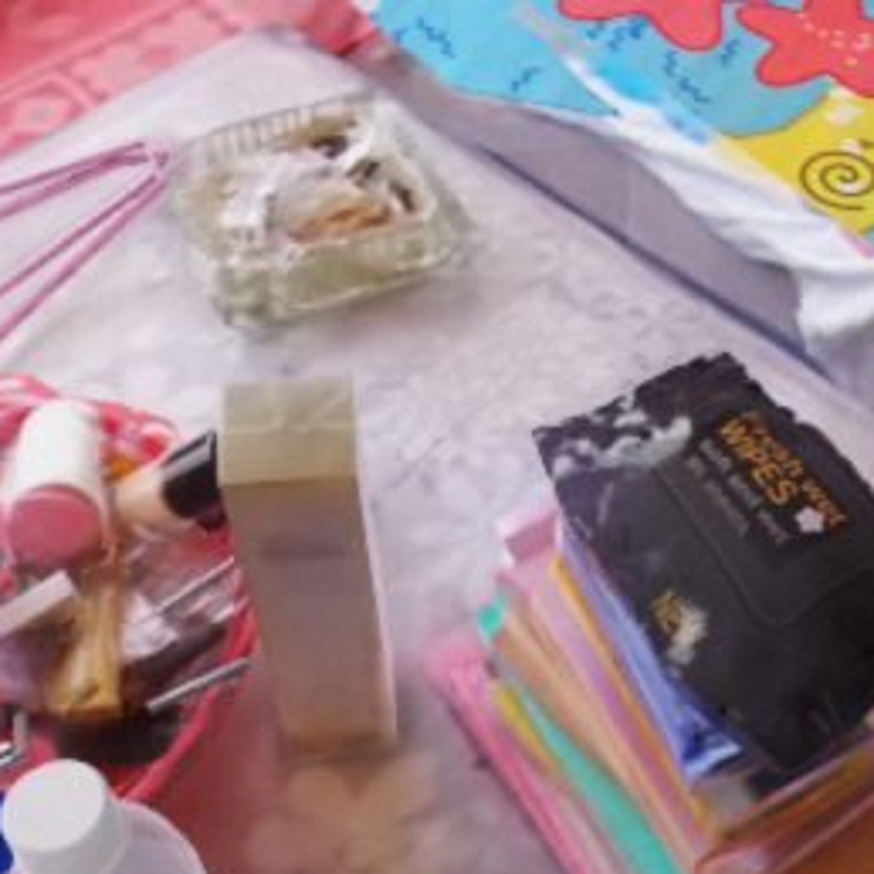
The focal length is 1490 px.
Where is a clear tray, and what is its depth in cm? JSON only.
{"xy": [326, 174], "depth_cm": 92.5}
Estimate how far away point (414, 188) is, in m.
0.893
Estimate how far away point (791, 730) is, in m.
0.549
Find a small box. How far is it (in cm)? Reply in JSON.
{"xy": [306, 557], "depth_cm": 57.4}
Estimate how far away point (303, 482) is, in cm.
53.9
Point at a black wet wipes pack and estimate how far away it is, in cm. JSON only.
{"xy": [669, 489], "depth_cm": 59.4}
